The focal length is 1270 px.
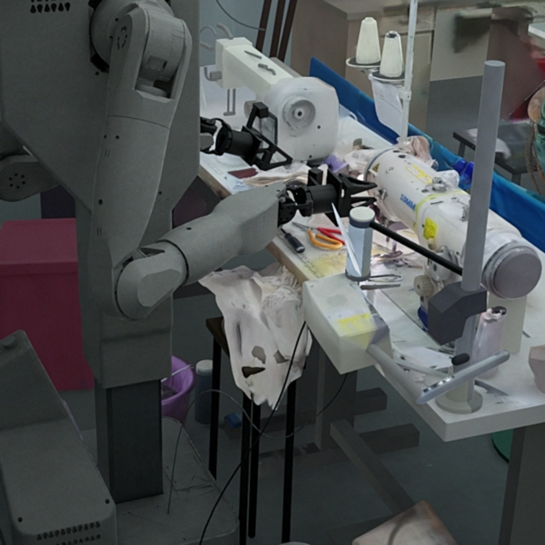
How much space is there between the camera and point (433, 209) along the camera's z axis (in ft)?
8.052

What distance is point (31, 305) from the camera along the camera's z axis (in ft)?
11.651

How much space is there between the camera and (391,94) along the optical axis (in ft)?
10.854

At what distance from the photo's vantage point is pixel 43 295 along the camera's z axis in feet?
11.627

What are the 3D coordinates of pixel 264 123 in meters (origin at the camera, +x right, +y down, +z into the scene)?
(-0.021, -0.384, 3.258)

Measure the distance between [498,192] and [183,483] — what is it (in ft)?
3.715

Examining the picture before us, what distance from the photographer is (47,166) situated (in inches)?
94.00

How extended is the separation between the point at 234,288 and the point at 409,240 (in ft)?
2.256

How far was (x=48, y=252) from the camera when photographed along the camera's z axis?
3562mm

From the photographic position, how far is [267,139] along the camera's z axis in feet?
9.824

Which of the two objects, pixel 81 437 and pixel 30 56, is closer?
pixel 30 56

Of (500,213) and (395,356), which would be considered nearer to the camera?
(395,356)

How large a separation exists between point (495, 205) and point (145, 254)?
4.335ft

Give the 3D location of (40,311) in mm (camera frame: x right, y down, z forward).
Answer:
(-653, 110, 3563)

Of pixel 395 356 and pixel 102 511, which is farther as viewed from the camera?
pixel 102 511

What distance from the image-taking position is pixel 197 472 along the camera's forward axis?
2.925m

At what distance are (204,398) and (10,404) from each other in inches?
37.48
